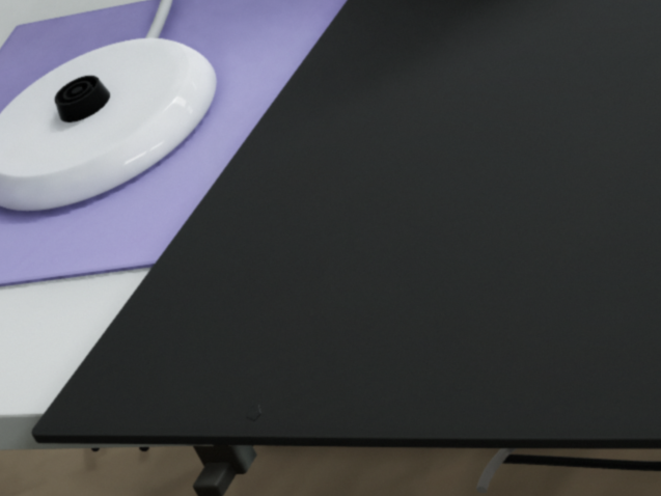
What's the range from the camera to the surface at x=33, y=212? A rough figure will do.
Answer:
As far as I can tell, the surface at x=33, y=212 is 1.4 m from the camera.
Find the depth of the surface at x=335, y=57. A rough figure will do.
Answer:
In camera coordinates, the surface at x=335, y=57 has a depth of 1.4 m.
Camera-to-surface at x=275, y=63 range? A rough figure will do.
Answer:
Along the camera's viewing axis, the surface at x=275, y=63 is 1.4 m out.
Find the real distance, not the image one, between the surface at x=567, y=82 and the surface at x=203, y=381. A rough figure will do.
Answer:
The segment joining the surface at x=567, y=82 and the surface at x=203, y=381 has a length of 0.2 m.
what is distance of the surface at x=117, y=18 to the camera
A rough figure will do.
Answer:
The camera's distance to the surface at x=117, y=18 comes out to 1.6 m.
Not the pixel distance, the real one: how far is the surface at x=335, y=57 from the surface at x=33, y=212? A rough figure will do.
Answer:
In the real scene, the surface at x=335, y=57 and the surface at x=33, y=212 are separated by 0.2 m, point to point.
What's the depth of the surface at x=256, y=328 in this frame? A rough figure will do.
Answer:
Seen from the camera, the surface at x=256, y=328 lies at a depth of 1.2 m.
